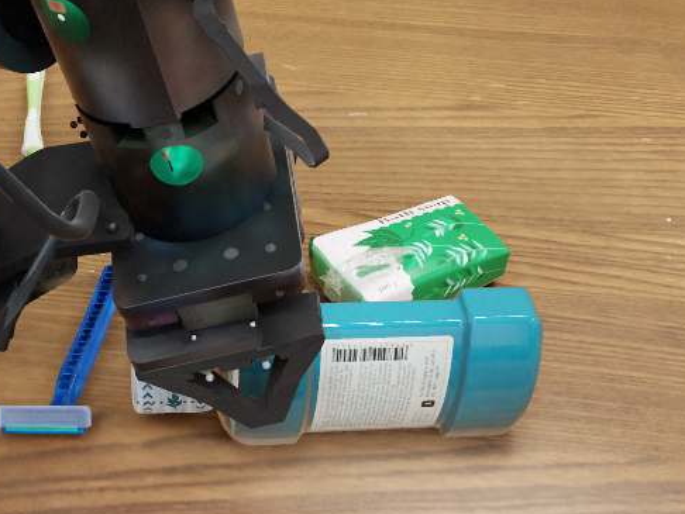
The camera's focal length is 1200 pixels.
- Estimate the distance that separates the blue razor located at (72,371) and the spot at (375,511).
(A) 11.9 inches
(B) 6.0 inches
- (B) 6.0 inches
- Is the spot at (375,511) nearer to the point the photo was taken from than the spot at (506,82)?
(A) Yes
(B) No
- (A) Yes
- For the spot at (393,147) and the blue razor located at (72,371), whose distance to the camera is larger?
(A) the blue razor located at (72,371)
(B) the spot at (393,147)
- (B) the spot at (393,147)
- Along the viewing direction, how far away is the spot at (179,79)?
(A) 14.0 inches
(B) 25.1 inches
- (A) 14.0 inches
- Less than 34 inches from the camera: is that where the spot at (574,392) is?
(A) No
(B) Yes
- (B) Yes
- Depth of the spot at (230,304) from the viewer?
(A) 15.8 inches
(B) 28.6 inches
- (A) 15.8 inches
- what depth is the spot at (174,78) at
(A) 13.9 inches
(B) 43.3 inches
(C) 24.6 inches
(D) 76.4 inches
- (A) 13.9 inches
